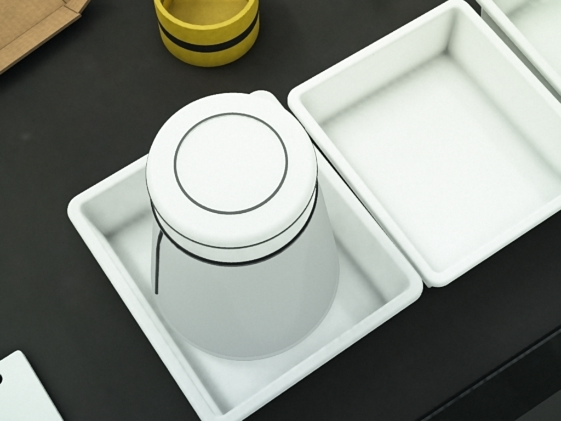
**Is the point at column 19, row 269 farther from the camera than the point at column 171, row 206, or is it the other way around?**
the point at column 19, row 269

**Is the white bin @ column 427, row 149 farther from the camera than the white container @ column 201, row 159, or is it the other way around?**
the white bin

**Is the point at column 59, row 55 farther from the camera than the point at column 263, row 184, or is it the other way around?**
the point at column 59, row 55

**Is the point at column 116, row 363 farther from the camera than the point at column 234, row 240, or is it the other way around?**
the point at column 116, row 363

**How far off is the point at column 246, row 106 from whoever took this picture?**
20.2 inches

